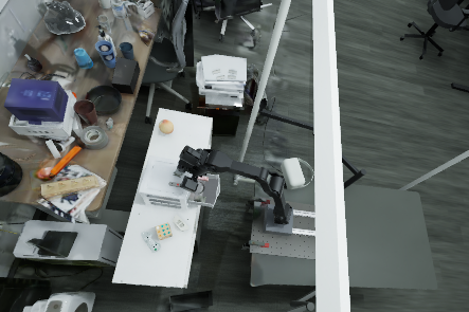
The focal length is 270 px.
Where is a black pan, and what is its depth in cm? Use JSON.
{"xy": [107, 103], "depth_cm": 151.0}
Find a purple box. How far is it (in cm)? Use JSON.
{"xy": [32, 109], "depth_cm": 117.0}
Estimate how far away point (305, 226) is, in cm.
148.6
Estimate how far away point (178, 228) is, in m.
1.28
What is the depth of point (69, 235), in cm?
154.4
